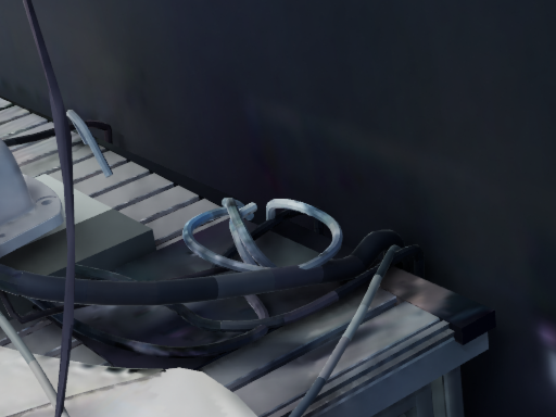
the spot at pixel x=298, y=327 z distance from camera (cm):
77.7
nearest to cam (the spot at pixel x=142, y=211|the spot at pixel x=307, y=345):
spot at pixel x=307, y=345
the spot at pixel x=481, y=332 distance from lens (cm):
76.4
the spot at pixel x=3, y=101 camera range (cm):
126.6
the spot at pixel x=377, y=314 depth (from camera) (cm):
79.6
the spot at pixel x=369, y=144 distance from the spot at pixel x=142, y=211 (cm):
21.3
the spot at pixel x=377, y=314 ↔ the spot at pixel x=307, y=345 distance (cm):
6.0
